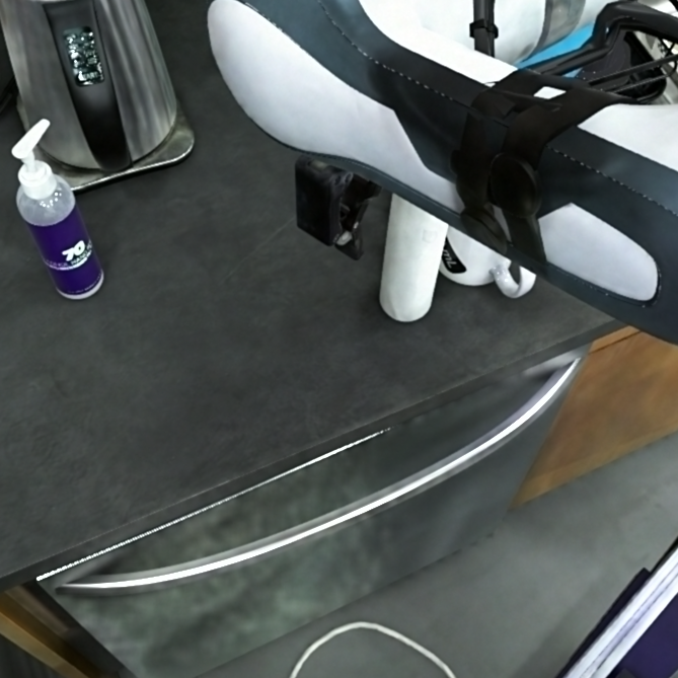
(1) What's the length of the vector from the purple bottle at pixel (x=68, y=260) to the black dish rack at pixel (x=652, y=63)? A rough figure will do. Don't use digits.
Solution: Sixty centimetres
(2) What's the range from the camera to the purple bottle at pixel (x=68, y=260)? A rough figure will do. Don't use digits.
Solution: Ninety-one centimetres
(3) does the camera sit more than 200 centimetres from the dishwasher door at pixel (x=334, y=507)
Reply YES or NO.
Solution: NO
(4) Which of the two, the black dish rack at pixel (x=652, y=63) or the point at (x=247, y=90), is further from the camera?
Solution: The black dish rack at pixel (x=652, y=63)
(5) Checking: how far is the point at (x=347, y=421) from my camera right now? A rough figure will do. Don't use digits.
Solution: Ninety-one centimetres
